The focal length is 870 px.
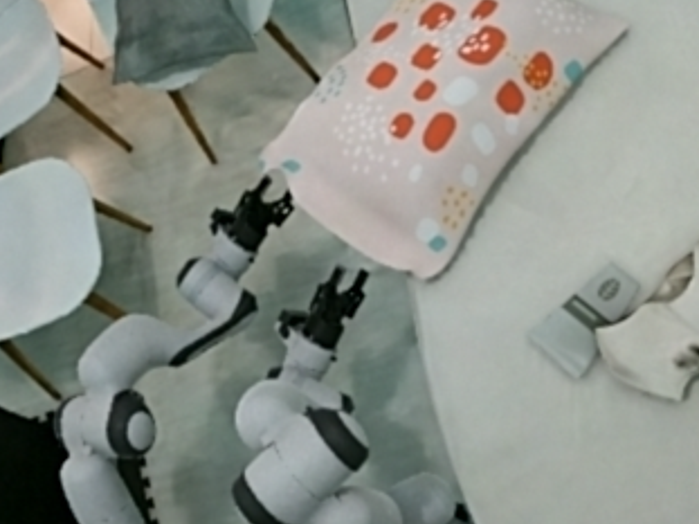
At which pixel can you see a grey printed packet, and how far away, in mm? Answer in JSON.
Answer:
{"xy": [574, 342], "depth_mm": 1492}

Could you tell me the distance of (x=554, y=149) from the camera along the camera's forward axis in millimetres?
1655

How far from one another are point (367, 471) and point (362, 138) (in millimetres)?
796

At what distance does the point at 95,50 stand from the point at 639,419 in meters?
2.206

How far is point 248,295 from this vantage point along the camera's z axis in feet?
5.833

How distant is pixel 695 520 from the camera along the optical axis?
1.343m

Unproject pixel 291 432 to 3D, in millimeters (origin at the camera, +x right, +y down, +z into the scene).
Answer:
(-86, 246, 1239)

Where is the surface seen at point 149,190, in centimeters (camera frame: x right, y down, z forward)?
(-58.8, -20.0, 250.5)

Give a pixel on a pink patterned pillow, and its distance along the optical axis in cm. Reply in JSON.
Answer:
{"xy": [495, 48], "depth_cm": 161.4}

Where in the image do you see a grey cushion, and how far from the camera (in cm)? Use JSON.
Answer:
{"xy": [192, 7], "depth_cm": 196.9}

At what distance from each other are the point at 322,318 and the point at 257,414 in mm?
422

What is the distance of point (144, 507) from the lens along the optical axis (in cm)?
210.9

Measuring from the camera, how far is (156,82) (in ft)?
6.914

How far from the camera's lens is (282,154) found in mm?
1756

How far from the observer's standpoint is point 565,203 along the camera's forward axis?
1.604 m

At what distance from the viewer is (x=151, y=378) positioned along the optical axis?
2257 mm
